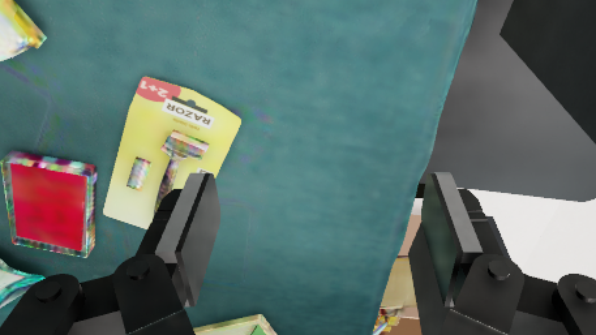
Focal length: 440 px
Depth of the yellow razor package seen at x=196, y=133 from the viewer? 41.9 centimeters
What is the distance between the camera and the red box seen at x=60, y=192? 45.6 centimeters
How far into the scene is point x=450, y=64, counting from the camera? 36.3 centimeters
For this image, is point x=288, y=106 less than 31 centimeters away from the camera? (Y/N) N
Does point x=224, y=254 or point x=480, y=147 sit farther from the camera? Point x=480, y=147
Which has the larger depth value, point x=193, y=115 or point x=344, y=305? Point x=344, y=305
